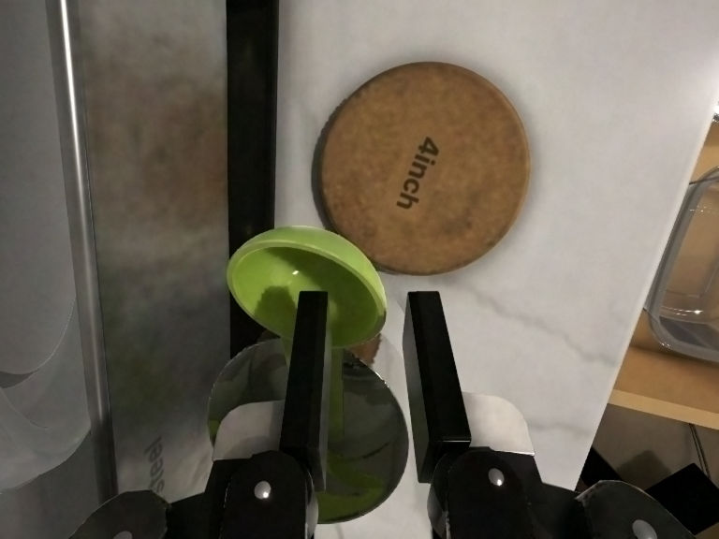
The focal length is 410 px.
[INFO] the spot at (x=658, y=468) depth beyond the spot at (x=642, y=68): 0.993 meters
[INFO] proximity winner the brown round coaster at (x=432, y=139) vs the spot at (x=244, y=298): The spot at (x=244, y=298)
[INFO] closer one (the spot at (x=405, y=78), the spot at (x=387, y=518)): The spot at (x=405, y=78)
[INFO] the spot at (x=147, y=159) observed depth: 0.105 meters
